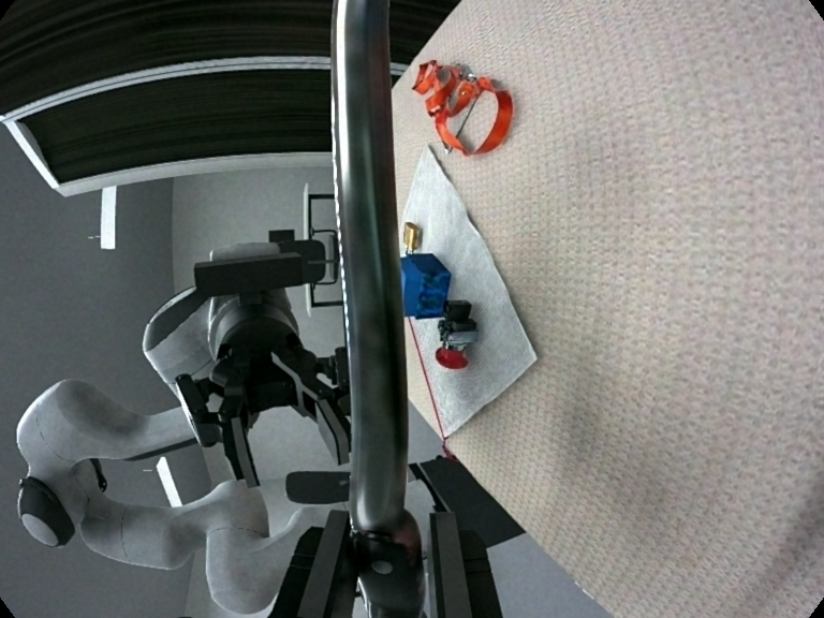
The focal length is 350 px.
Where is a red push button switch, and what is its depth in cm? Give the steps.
Pixel: (452, 327)
Opposite edges: (455, 369), (460, 300)
Apparent span = sqrt((460 - 455)**2 + (369 - 300)**2) = 69 px
True span ~ 7.3 cm
Depth = focal length * true span / apparent span = 350 * 7.3 / 69 = 37.0 cm
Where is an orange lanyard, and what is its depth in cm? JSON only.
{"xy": [452, 120], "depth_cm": 37.8}
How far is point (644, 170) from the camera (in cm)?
16.3
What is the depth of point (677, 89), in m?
0.126
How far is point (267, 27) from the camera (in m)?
0.381
